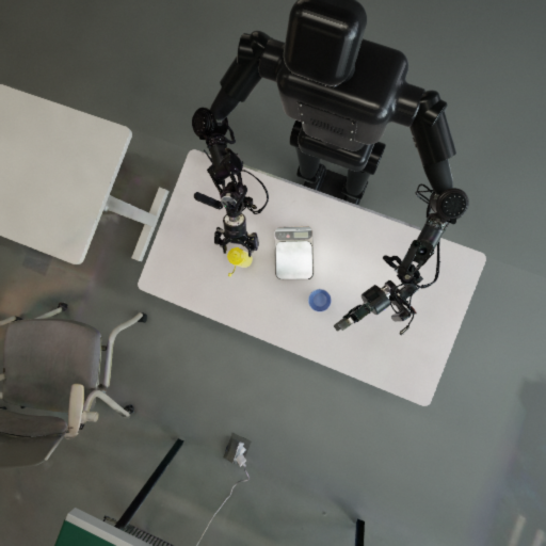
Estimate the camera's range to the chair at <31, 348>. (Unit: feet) 6.9 feet.
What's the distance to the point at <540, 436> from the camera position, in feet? 7.3 feet.
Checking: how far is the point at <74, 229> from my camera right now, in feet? 5.9 feet.
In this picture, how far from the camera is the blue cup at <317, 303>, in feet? 5.4 feet.
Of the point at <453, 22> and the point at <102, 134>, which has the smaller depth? The point at <102, 134>.
